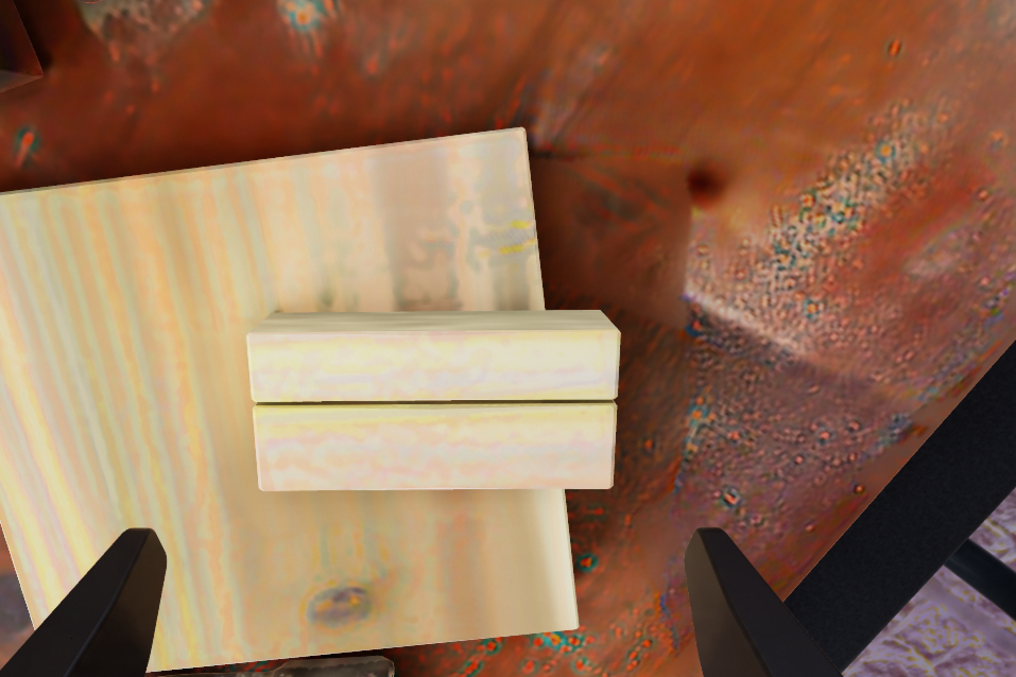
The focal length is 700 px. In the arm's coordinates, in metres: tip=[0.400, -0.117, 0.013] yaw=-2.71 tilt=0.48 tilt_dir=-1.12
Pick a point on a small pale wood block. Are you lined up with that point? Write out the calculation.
Small pale wood block: pixel (341, 409)
Spot straight below the gripper: (430, 468)
Gap right in the image ~ -0.018 m
Gap up in the image ~ 0.013 m
Image right, in the arm's axes = (cos(yaw), sin(yaw)) = (cos(-2.71), sin(-2.71)) = (-0.908, -0.418)
Image up, in the arm's axes = (-sin(yaw), cos(yaw)) = (0.418, -0.908)
Move = gap right * image right + gap up * image up = -0.018 * (-0.908, -0.418) + 0.013 * (0.418, -0.908) = (0.022, -0.004) m
Goal = tip + move = (0.400, -0.117) + (0.022, -0.004) = (0.422, -0.121) m
Length of the move = sqrt(0.022**2 + (-0.004)**2) = 0.022 m
Lined up (within 0.02 m)? 0.022 >= 0.02, so no
